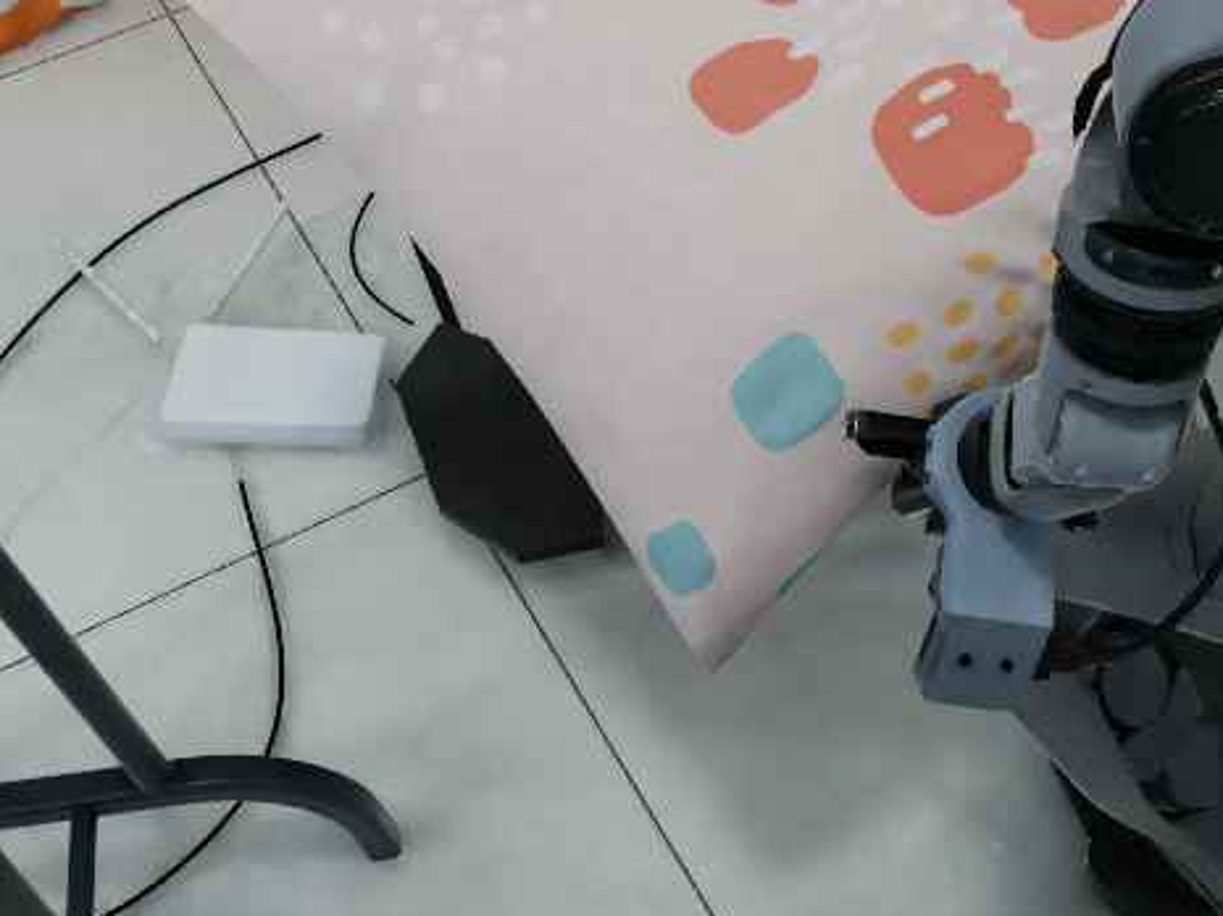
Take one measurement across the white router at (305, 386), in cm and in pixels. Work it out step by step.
Physical span ≈ 16.8 cm
Endpoints: (168, 382), (386, 389)
Span in pixels = √((386 - 168)² + (389 - 382)²) = 218 px
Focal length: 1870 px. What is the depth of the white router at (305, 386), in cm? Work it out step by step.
Depth = focal length × physical span / span in pixels = 1870 × 16.8 / 218 = 144.1 cm
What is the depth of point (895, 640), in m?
1.358
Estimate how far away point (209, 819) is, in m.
1.289
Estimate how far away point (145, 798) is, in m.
1.149
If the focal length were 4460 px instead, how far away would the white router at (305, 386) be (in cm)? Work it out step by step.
Depth = focal length × physical span / span in pixels = 4460 × 16.8 / 218 = 343.7 cm
